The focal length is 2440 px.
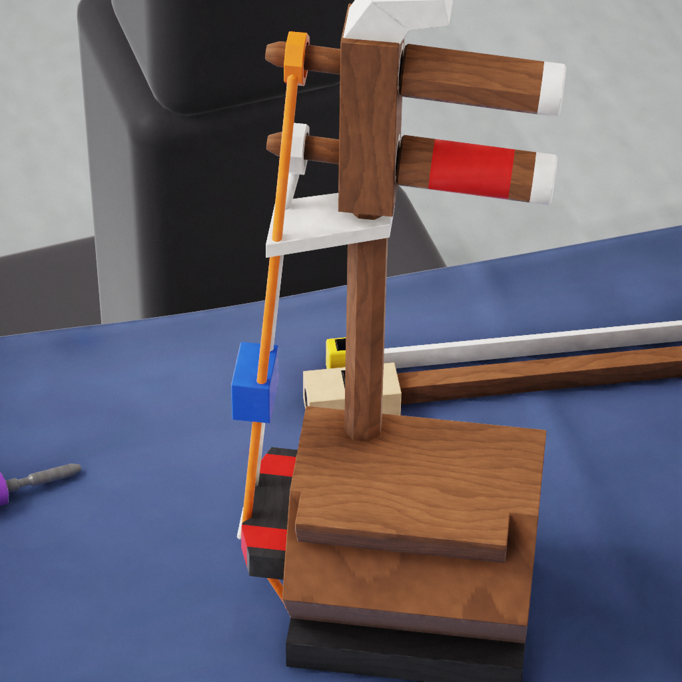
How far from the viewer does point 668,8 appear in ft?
7.839

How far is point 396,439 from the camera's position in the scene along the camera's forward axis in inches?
34.69

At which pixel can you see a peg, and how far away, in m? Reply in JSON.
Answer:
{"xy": [447, 86], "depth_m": 0.760}

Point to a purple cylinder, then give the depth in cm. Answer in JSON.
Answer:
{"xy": [7, 487], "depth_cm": 96.7}

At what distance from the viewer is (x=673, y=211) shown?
7.140 feet

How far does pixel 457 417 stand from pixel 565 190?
120.8 centimetres

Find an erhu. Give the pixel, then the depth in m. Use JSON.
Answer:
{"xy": [451, 538], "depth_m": 0.848}

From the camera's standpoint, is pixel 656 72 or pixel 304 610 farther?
pixel 656 72

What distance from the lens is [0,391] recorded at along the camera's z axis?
3.334 feet

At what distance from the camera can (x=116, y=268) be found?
1483 millimetres

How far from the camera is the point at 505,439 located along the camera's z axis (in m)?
0.882

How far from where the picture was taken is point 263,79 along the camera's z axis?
4.355ft

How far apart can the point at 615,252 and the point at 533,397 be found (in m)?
0.099

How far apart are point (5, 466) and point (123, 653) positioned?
4.29 inches

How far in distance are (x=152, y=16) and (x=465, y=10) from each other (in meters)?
1.125

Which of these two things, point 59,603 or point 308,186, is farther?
point 308,186

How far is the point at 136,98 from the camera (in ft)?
4.404

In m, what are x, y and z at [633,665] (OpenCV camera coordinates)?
(0.110, 0.122, 0.918)

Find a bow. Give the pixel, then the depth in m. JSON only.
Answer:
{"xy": [493, 385], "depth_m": 1.013}

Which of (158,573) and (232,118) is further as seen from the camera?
(232,118)

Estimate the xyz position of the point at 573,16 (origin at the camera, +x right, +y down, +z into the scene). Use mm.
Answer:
(226, -316, 2378)
